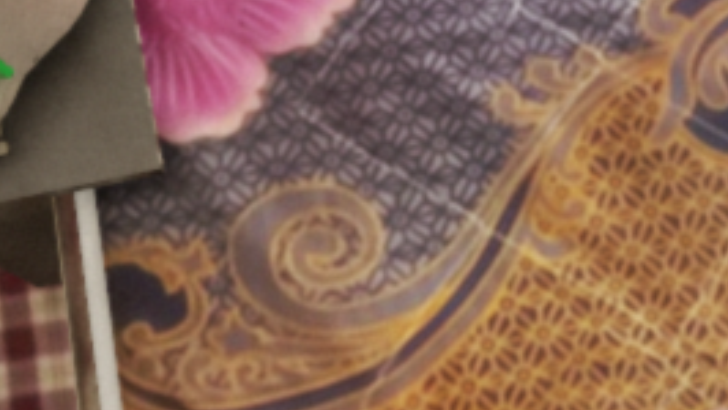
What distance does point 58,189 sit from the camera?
0.75 metres

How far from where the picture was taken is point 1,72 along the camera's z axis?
28.01 inches

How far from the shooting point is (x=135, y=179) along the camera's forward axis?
29.78 inches

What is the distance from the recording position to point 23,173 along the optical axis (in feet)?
2.45
